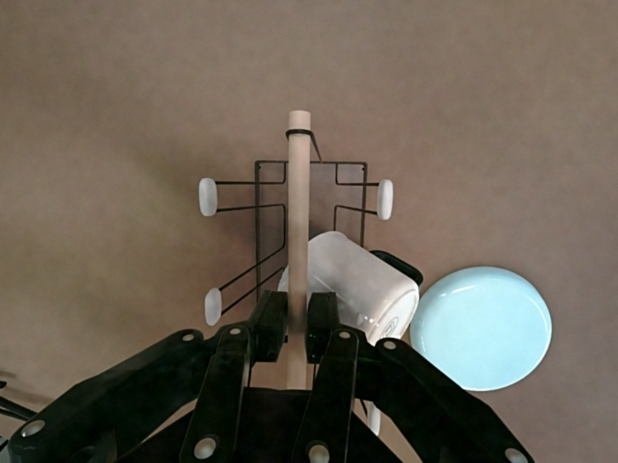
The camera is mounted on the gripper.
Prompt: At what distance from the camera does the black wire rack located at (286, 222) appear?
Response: The black wire rack located at (286, 222) sits about 33.1 centimetres away.

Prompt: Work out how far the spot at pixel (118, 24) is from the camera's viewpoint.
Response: 32.9 centimetres or so.

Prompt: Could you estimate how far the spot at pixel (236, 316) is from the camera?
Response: Its depth is about 39.8 centimetres.

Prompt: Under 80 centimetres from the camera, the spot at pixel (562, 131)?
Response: yes

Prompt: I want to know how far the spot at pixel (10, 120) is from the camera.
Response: Somewhere near 36.0 centimetres.

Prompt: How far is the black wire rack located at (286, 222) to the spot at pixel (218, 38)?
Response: About 23.7 centimetres, straight-line.

